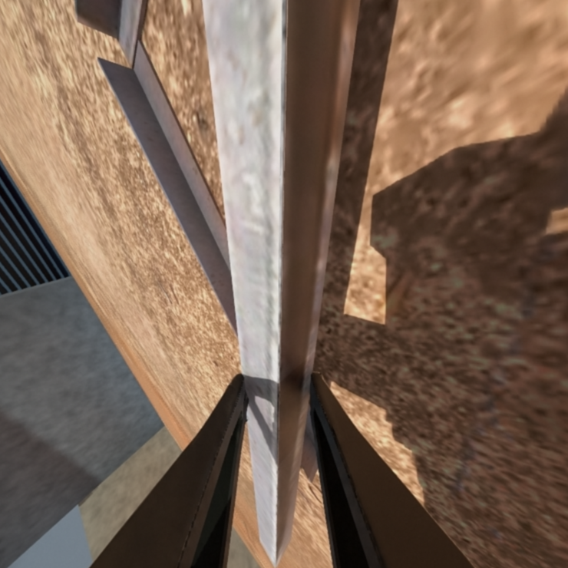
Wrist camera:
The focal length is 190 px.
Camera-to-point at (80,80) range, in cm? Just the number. 19.7
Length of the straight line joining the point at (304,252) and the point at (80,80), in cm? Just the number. 34.8
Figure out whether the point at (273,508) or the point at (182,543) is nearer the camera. point at (182,543)
